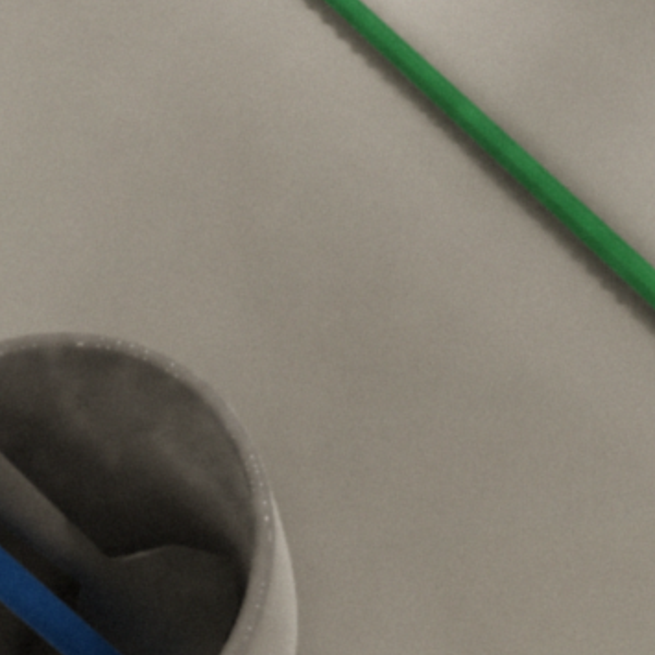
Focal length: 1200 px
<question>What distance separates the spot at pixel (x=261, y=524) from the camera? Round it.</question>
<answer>0.21 m</answer>
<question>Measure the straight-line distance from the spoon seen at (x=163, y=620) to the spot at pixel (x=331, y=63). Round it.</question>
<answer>0.20 m</answer>
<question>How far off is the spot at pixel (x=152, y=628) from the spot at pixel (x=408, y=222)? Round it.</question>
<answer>0.15 m</answer>
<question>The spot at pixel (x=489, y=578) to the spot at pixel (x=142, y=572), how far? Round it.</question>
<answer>0.09 m</answer>
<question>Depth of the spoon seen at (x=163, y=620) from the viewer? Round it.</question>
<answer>0.28 m</answer>
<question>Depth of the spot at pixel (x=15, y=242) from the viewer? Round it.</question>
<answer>0.37 m</answer>
